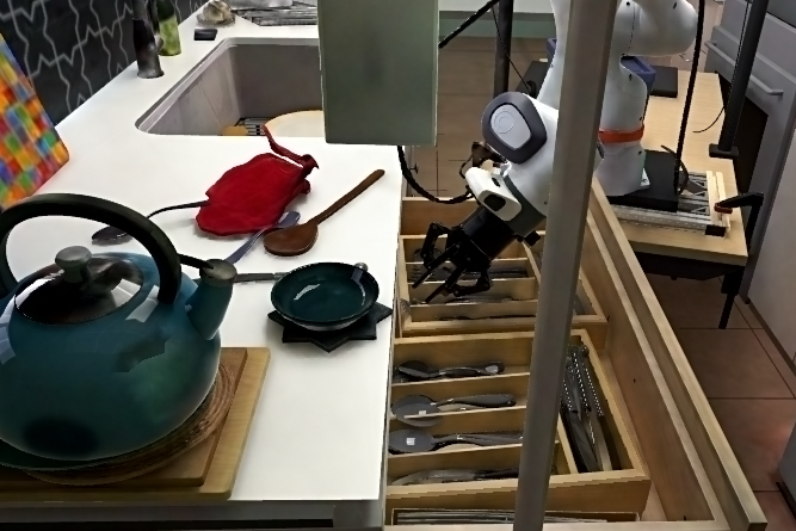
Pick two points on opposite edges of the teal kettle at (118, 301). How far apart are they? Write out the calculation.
True span ≈ 20.4 cm
Edge pixels: (118, 204), (118, 454)
Span in the image = 454 − 204 = 250 px
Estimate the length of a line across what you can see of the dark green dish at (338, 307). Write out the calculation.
True span ≈ 12.3 cm
Edge pixels: (271, 296), (378, 296)
Span in the image = 378 − 271 = 107 px
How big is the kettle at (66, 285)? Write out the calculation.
True span ≈ 9.9 cm
Edge pixels: (21, 285), (142, 285)
Span in the image = 142 − 21 = 121 px
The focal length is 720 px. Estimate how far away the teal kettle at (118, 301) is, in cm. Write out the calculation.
Depth = focal length × true span ÷ span in the image = 720 × 20.4 ÷ 250 = 58.8 cm
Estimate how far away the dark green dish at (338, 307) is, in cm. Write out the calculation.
Depth = focal length × true span ÷ span in the image = 720 × 12.3 ÷ 107 = 82.8 cm
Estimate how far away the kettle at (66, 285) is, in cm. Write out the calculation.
Depth = focal length × true span ÷ span in the image = 720 × 9.9 ÷ 121 = 58.9 cm
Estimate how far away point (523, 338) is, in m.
1.076
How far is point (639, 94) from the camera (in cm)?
143.4
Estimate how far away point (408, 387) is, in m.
1.014
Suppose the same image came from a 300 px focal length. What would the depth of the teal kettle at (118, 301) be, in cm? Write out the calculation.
Depth = focal length × true span ÷ span in the image = 300 × 20.4 ÷ 250 = 24.5 cm
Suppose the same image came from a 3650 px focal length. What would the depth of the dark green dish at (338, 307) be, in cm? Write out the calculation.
Depth = focal length × true span ÷ span in the image = 3650 × 12.3 ÷ 107 = 419.6 cm
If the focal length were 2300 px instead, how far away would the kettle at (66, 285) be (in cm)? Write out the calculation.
Depth = focal length × true span ÷ span in the image = 2300 × 9.9 ÷ 121 = 188.2 cm
